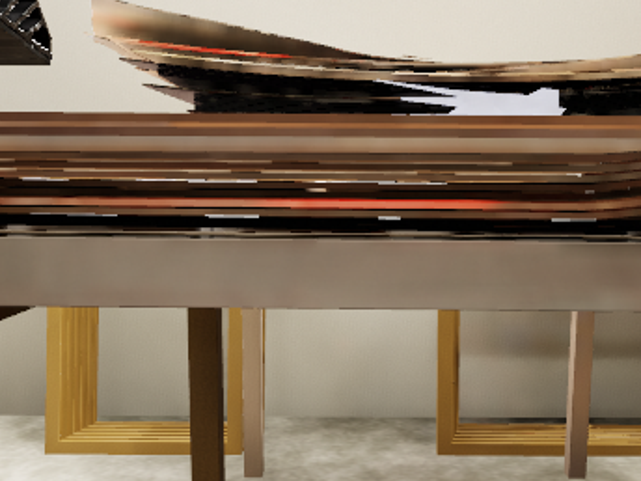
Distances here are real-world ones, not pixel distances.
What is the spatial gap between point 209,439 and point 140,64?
69.1 cm

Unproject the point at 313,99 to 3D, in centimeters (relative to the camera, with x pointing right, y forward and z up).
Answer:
(-0.4, 72.5, 13.7)

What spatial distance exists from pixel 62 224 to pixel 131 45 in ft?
2.078

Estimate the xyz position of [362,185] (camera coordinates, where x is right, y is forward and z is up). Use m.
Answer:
(0.012, 0.199, 0.015)

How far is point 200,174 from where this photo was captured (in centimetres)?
19.6

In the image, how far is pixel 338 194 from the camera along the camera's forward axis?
0.204 m

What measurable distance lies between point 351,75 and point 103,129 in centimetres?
59.6

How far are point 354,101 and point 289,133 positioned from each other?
0.601 metres

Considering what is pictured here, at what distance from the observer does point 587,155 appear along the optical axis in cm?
17.5

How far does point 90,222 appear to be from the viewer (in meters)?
0.212

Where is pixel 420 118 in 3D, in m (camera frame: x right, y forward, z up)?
(0.019, 0.136, 0.022)

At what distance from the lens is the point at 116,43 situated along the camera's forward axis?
80.4 cm

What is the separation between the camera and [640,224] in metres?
0.192

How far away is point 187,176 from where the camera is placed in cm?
19.6

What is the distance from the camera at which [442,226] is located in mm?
199

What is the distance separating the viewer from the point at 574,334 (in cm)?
197.1
